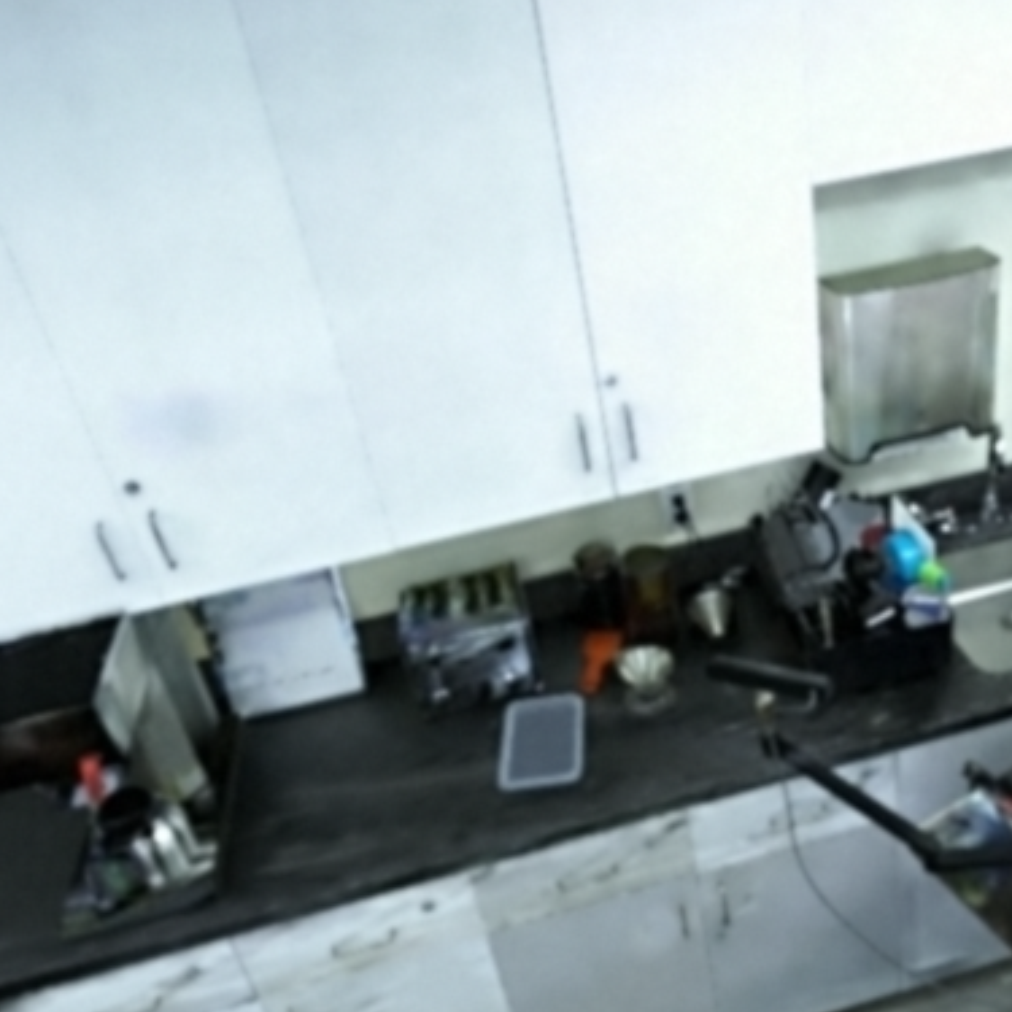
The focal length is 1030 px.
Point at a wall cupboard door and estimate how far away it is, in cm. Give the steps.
Pixel: (713, 284)
Opposite edges: (564, 185), (809, 144)
Size in the image = √((809 − 564)² + (185 − 144)²) = 248 px
Physical size ≈ 39.6 cm
Depth = focal length × physical size ÷ size in the image = 1030 × 39.6 ÷ 248 = 164.5 cm
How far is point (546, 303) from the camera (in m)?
1.646
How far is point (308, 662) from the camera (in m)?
2.127
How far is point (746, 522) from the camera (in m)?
2.329
